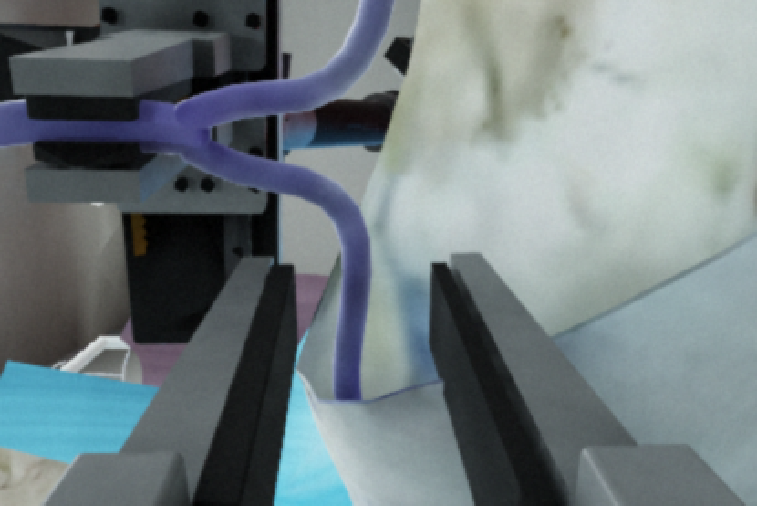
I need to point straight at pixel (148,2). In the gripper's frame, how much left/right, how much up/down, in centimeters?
Left: 4.7 cm, up: 4.3 cm
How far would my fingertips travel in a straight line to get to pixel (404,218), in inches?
1.5 in
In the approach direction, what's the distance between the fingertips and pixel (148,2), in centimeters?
7.2 cm
